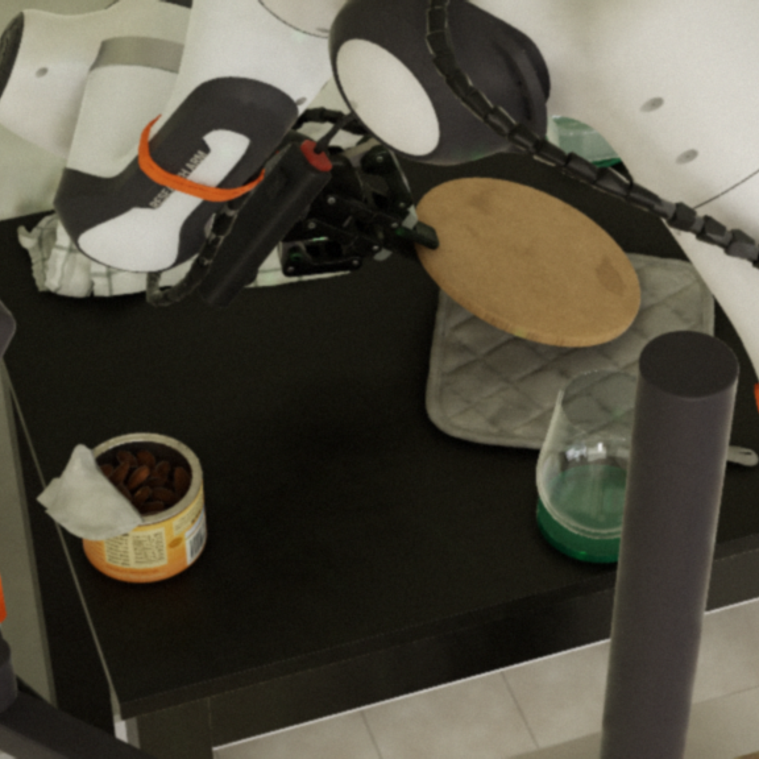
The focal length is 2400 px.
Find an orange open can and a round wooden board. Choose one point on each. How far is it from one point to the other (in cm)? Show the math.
Orange open can: pixel (153, 551), depth ≈ 161.1 cm
Round wooden board: pixel (493, 228), depth ≈ 181.3 cm
Difference in the image plane ≈ 32.4 cm
Depth difference = 181.3 − 161.1 = 20.2 cm
Straight-line distance = √(difference in the image plane² + depth difference²) = √(32.4² + 20.2²) = 38.2 cm
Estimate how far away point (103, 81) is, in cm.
151.1
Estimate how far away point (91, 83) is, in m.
1.52
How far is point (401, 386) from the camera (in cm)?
177.7
